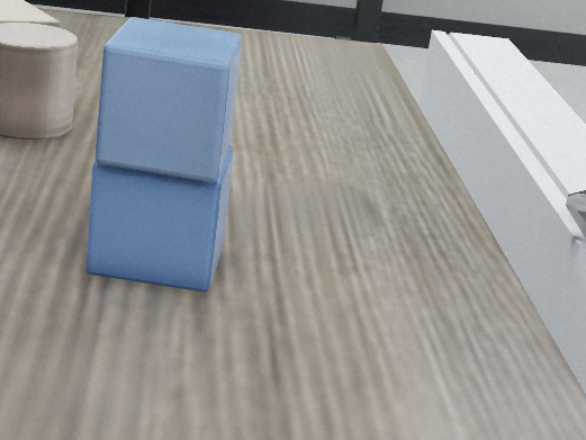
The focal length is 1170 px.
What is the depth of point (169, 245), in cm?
26.7
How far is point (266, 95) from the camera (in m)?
0.428
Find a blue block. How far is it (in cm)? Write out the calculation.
Position in the image: (190, 107)
Edge pixels: (100, 88), (233, 108)
Apparent span = sqrt((233 - 100)^2 + (108 - 88)^2) = 134 px
Actual span: about 3.1 cm
Depth = focal length * actual span / apparent span = 1170 * 3.1 / 134 = 27.1 cm
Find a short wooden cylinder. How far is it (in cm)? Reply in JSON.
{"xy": [12, 80], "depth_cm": 34.4}
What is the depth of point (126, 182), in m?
0.263
